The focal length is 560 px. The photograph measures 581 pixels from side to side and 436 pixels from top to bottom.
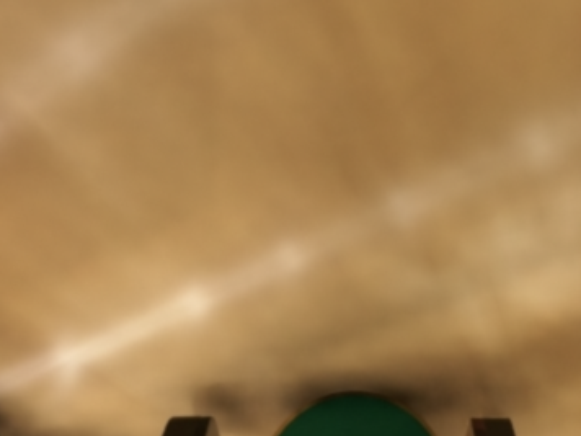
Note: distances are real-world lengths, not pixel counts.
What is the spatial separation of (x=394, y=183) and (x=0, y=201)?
0.149ft

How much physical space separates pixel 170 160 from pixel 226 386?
0.157 feet

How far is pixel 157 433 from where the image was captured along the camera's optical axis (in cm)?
11.0

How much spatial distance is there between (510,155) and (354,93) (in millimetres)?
19

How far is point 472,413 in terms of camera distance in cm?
10.0

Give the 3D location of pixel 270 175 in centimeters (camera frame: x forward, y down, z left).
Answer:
(6.5, -0.5, 0.2)

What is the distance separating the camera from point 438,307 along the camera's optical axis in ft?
0.260

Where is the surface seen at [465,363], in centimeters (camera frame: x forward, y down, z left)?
(8.9, 2.4, -2.9)

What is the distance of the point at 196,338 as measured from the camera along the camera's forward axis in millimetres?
87

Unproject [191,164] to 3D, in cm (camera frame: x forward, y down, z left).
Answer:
(6.5, -0.6, 1.0)

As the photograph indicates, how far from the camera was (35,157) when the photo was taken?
0.066 metres

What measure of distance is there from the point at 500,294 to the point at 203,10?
5.3cm

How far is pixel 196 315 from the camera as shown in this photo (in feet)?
0.274

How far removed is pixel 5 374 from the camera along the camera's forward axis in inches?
3.82

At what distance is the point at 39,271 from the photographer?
79 millimetres

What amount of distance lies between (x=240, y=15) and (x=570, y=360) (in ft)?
0.242

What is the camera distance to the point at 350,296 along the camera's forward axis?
7.9 centimetres

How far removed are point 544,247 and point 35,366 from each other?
8.0 cm
